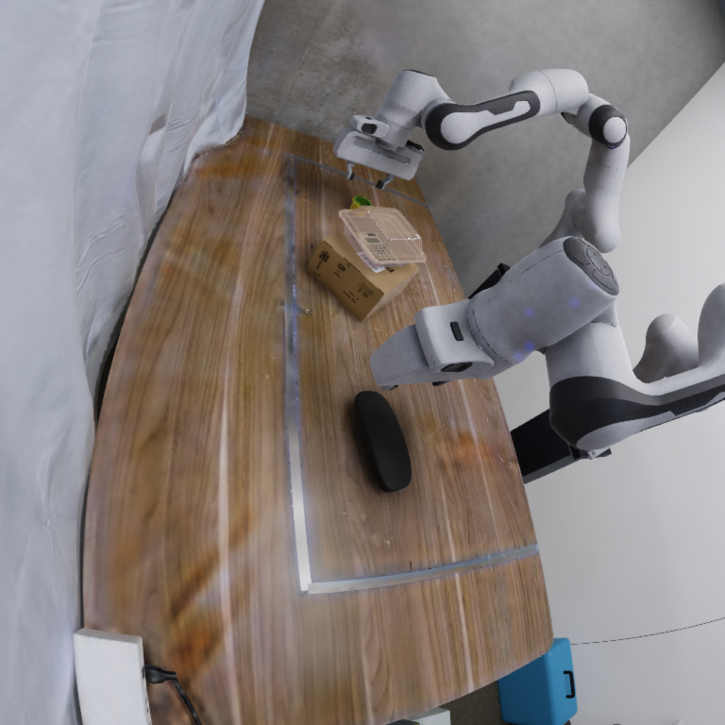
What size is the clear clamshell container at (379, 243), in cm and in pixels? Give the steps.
Actual span ≈ 12.3 cm
Opposite edges: (349, 241), (415, 230)
Apparent span = √((415 − 349)² + (241 − 230)²) = 67 px
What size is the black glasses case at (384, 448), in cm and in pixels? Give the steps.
Actual span ≈ 16.0 cm
Opposite edges: (365, 390), (398, 490)
Apparent span = √((398 − 365)² + (490 − 390)²) = 105 px
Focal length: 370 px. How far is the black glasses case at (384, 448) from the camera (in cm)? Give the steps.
Distance = focal length × actual span / apparent span = 370 × 16.0 / 105 = 56.4 cm
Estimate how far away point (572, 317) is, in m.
0.286
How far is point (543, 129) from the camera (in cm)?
108.3
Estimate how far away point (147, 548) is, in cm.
33.0
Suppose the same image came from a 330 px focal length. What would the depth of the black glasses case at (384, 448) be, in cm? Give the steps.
Distance = focal length × actual span / apparent span = 330 × 16.0 / 105 = 50.3 cm
